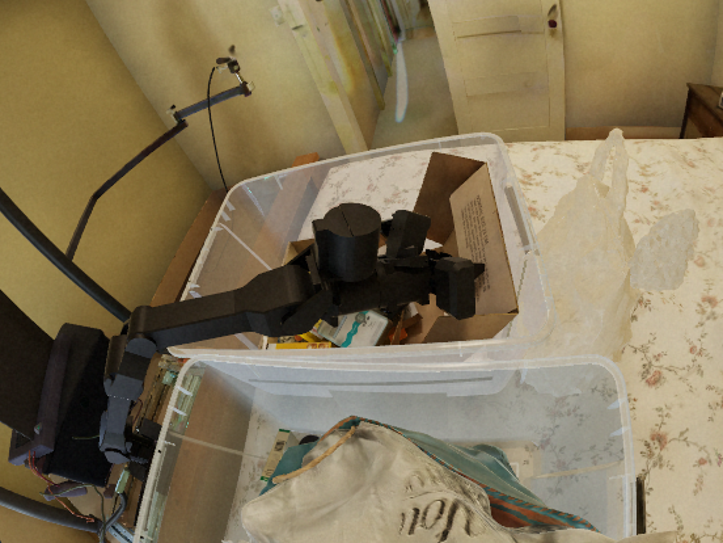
Q: Please report the distance between the lens and the surface at column 355, row 227.
a) 24 inches
b) 43 inches
c) 13 inches
d) 78 inches
A: c) 13 inches
Q: depth check: the surface at column 465, row 249 beyond the surface at column 271, row 64?
a) Yes
b) No
A: b) No
Q: Of the surface at column 284, row 537 and the surface at column 146, row 432, which has the smaller depth?
a) the surface at column 284, row 537
b) the surface at column 146, row 432
A: a) the surface at column 284, row 537
Q: Looking at this photo, what's the depth of the surface at column 155, row 398?
a) 186 inches
b) 100 inches
c) 29 inches
d) 54 inches
A: c) 29 inches
Q: Report the depth value at the surface at column 224, row 303.
a) 63 inches
b) 14 inches
c) 30 inches
A: b) 14 inches
Q: What's the length of the vector from the surface at column 284, row 537 to the surface at column 271, row 64?
a) 87 inches
b) 47 inches
c) 162 inches
A: a) 87 inches
